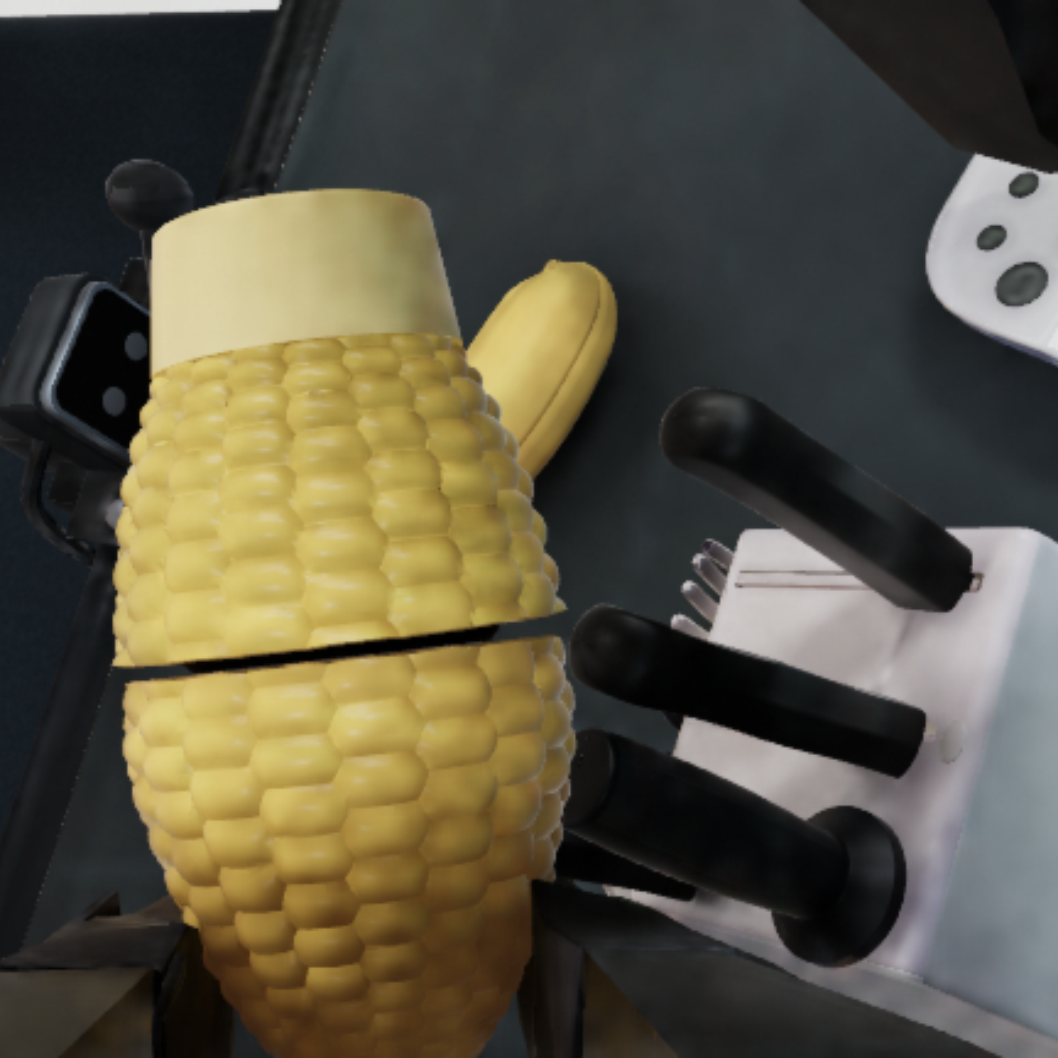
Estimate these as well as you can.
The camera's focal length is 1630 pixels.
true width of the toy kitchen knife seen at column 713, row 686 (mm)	11
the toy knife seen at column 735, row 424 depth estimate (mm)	222
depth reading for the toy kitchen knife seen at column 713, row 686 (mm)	220
